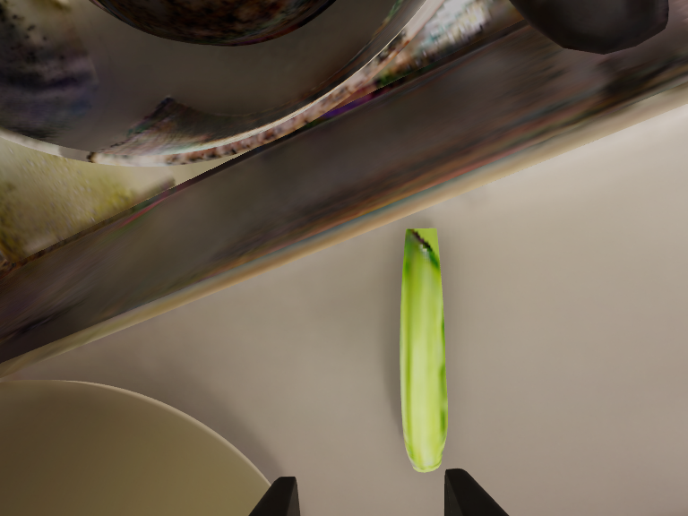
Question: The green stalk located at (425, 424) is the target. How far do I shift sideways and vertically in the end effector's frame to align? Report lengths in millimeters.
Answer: Right by 13 mm, then down by 12 mm.

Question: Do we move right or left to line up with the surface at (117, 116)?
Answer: Left.

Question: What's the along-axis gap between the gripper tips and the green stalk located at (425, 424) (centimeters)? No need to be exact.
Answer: 4 cm.

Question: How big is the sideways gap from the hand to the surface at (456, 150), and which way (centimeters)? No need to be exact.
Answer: Right by 3 cm.

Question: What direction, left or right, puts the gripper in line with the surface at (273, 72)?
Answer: Left.

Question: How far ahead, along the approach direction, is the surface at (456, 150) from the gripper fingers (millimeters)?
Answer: 106 mm.

